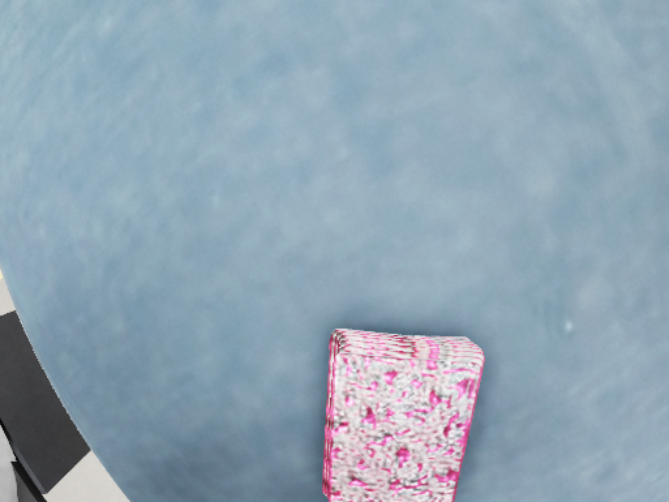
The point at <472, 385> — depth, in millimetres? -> 144 mm.
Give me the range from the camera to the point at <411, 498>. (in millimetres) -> 155 mm.
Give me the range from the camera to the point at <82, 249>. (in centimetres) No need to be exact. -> 18 cm.
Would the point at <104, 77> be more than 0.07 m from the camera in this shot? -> Yep.
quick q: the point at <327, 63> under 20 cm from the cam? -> Yep.
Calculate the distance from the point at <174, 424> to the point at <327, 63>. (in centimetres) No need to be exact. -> 19 cm.
